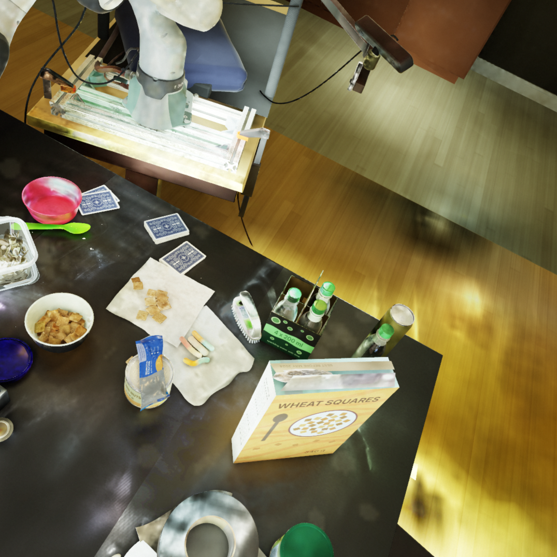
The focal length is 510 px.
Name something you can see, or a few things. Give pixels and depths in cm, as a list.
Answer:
- orange cereal box [276, 415]: 75.8 cm
- serviette [184, 302]: 109.0 cm

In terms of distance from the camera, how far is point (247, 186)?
157.5cm

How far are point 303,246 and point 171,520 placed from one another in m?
1.663

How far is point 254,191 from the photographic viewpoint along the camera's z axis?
2.487 metres

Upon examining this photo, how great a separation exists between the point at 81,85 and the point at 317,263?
1241 millimetres

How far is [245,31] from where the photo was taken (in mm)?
1929

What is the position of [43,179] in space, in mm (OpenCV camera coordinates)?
(-525, -221, 1146)

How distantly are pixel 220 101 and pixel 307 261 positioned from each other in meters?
0.904

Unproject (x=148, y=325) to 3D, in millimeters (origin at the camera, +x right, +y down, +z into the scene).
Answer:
(-263, 95, 1035)

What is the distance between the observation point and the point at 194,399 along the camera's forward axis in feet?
3.168

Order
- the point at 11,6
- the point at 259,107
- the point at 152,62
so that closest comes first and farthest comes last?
the point at 11,6, the point at 152,62, the point at 259,107

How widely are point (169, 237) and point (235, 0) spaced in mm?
1362

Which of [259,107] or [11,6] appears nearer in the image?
[11,6]

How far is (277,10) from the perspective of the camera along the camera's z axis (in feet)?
6.983

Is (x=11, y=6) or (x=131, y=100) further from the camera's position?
(x=131, y=100)

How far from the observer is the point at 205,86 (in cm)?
155.4

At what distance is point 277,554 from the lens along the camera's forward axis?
79.8 centimetres

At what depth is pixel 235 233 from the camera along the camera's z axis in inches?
89.88
